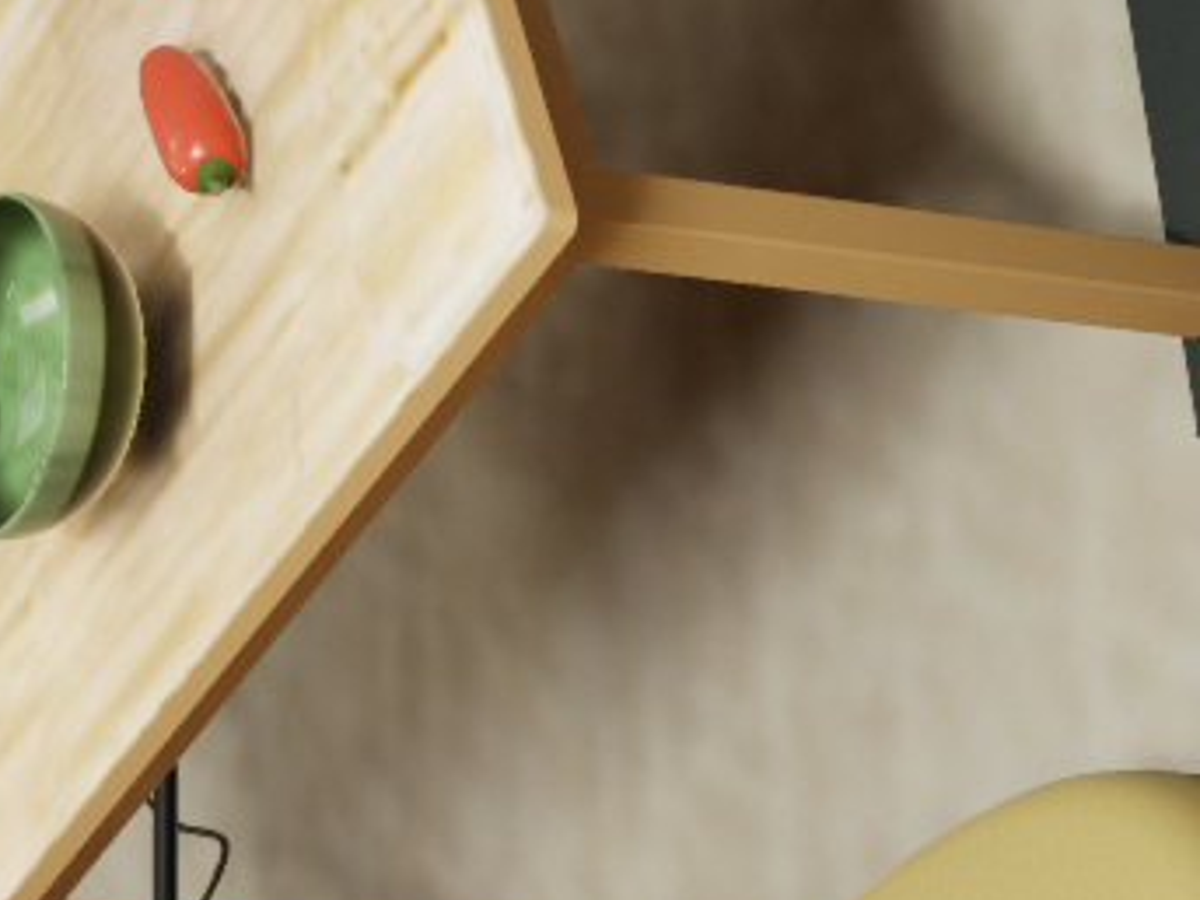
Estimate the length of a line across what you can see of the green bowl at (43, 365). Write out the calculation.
True size ≈ 18.0 cm
Edge pixels: (31, 196), (31, 534)
Apparent size = 534 - 196 = 338 px
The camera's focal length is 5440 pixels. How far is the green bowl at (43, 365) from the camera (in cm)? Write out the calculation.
Depth = focal length * true size / apparent size = 5440 * 18.0 / 338 = 289.7 cm
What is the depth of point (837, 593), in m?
3.19
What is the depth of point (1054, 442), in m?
3.01
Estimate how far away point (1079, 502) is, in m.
2.99
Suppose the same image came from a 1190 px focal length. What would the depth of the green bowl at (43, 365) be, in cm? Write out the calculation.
Depth = focal length * true size / apparent size = 1190 * 18.0 / 338 = 63.4 cm
